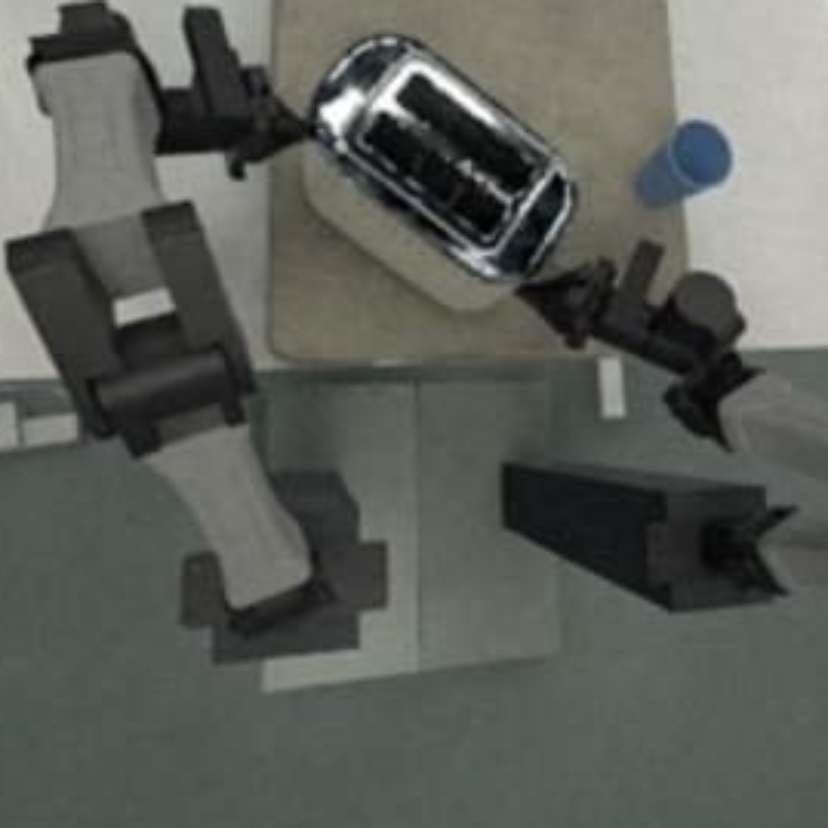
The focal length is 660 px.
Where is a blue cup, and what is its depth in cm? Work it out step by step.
Position in the image: (687, 167)
Endpoints: (649, 206), (723, 132)
Size in the image = sqrt((723 - 649)^2 + (206 - 132)^2) = 105 px
Physical size ≈ 11.7 cm
Distance = focal length * physical size / size in the image = 660 * 11.7 / 105 = 73.5 cm
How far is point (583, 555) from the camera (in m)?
1.025
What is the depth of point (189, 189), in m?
0.737
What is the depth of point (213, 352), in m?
0.373
